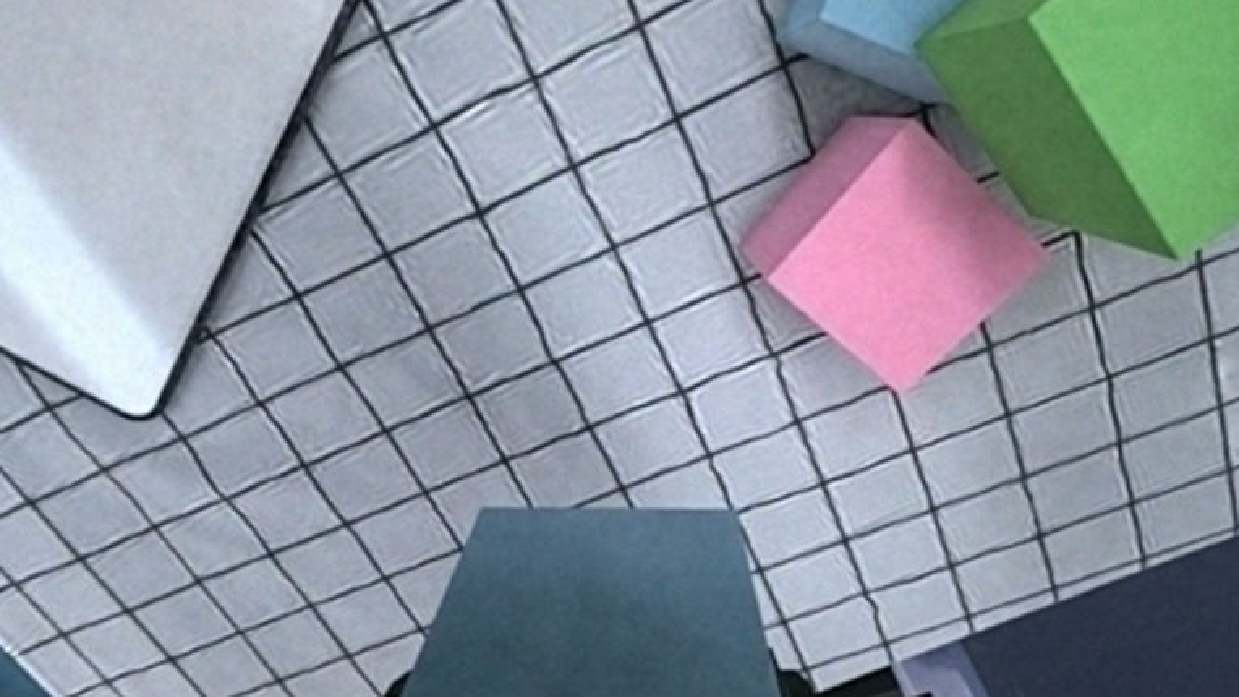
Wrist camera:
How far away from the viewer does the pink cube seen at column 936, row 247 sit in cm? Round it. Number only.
23
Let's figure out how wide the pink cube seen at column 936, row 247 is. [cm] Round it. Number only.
9
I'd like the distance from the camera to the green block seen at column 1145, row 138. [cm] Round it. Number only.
15
